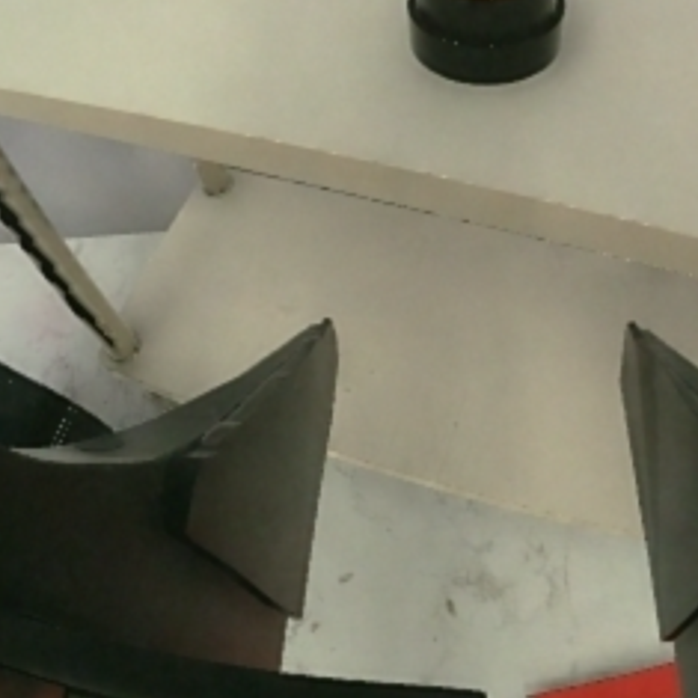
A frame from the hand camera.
In the real scene, the small jar located at (509, 16) and the surface at (135, 81) are separated by 120 millimetres, point to point.
In the real scene, the surface at (60, 322) and the surface at (604, 372) are separated by 470 millimetres, point to point.
In the real scene, the surface at (111, 1) and the surface at (449, 586) are separated by 396 millimetres, point to point.
In the real scene, the surface at (96, 277) and the surface at (601, 72) are separated by 543 millimetres, point to point.
The camera sees the small jar located at (509, 16) at a depth of 158 millimetres.
